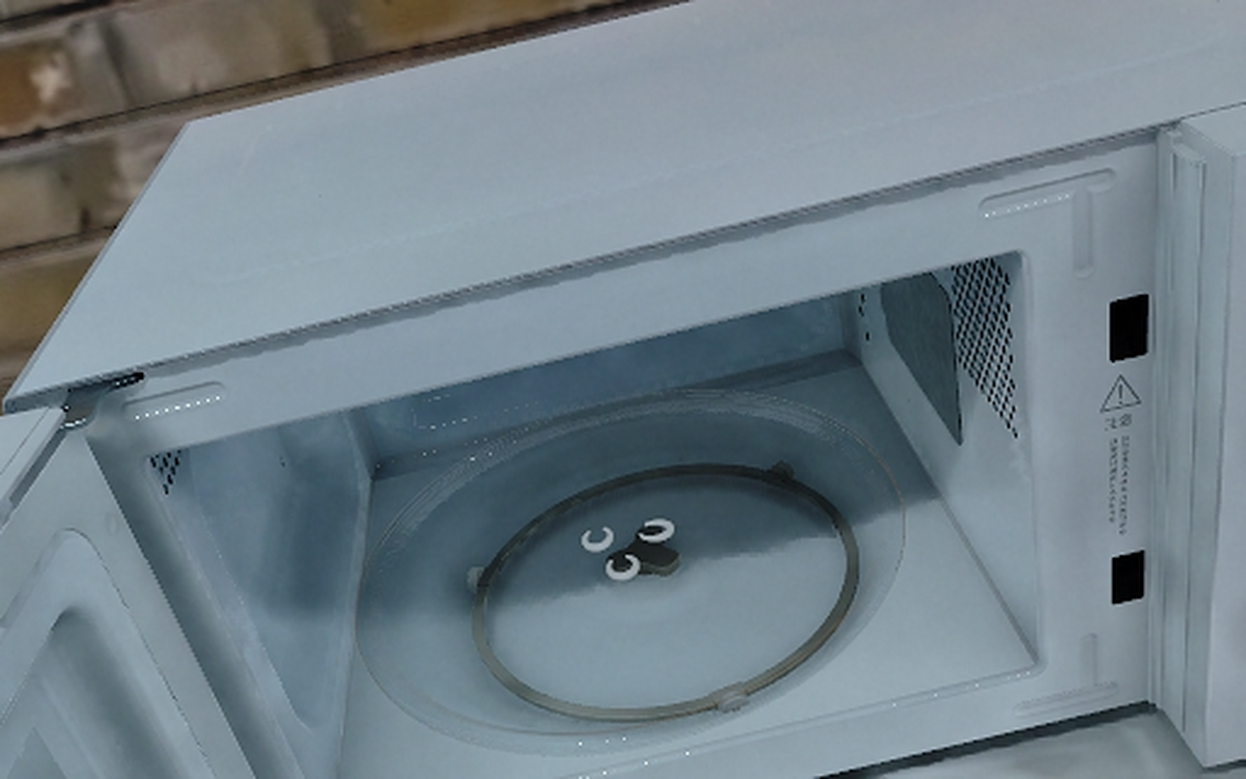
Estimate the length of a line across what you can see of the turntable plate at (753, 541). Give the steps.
Real span ≈ 25.0 cm
Edges: (357, 641), (902, 505)
Span in the image = sqrt((902 - 357)^2 + (641 - 505)^2) = 562 px
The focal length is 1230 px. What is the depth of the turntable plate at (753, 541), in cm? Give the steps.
Depth = focal length * real span / span in the image = 1230 * 25.0 / 562 = 54.7 cm
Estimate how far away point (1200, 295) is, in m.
0.367
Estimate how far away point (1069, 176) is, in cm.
36.4
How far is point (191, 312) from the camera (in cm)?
38.3
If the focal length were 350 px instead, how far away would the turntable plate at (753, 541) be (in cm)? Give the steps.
Depth = focal length * real span / span in the image = 350 * 25.0 / 562 = 15.6 cm
